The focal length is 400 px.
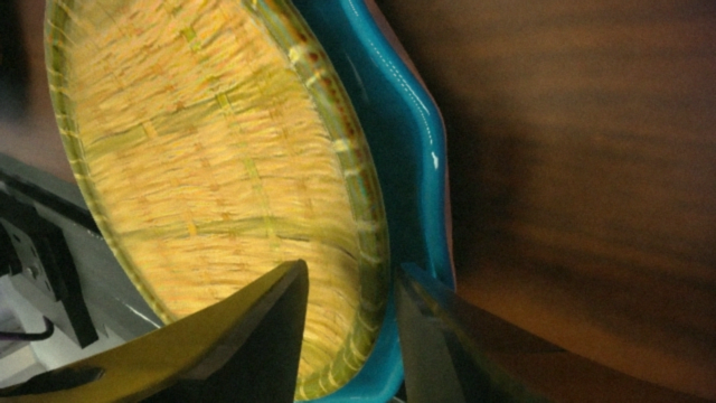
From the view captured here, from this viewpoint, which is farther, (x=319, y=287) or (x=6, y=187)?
(x=6, y=187)

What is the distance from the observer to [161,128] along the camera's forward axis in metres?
0.167

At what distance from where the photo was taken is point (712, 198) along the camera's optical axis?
0.087 meters

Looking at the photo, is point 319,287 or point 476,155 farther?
point 319,287

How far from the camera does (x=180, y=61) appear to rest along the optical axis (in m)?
0.139

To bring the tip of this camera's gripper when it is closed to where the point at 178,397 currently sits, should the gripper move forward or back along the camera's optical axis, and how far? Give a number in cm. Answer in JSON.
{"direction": "back", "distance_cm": 6.8}

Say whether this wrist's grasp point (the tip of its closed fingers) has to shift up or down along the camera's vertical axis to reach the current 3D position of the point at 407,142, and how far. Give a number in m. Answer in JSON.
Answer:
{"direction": "up", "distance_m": 0.031}

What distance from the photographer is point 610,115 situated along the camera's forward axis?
0.092 m

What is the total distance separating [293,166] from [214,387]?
0.086 meters

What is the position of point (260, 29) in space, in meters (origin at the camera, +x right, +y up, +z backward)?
(-0.025, 0.043, -0.101)

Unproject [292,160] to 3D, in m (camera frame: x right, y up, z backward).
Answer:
(-0.020, 0.012, -0.123)

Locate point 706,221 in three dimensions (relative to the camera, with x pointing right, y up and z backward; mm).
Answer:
(77, -4, -89)

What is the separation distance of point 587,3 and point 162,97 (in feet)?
0.473

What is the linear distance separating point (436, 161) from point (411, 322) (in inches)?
1.43

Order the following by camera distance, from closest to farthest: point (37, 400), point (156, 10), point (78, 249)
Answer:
point (37, 400) → point (156, 10) → point (78, 249)

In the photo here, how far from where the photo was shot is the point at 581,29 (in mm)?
89

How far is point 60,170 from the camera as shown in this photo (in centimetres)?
31.2

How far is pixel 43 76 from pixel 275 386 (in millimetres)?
296

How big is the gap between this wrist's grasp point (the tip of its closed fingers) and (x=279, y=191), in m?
0.042

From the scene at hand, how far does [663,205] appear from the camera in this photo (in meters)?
0.093

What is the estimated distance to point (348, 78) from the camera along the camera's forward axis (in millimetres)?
117

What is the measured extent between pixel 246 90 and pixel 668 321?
13.2 centimetres

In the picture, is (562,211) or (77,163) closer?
(562,211)

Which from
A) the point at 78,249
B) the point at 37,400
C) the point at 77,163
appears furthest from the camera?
the point at 78,249

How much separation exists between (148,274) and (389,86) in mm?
166

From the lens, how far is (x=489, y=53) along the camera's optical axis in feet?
0.335

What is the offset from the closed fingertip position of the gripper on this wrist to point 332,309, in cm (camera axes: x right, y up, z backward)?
(-0.6, -2.1, -2.4)
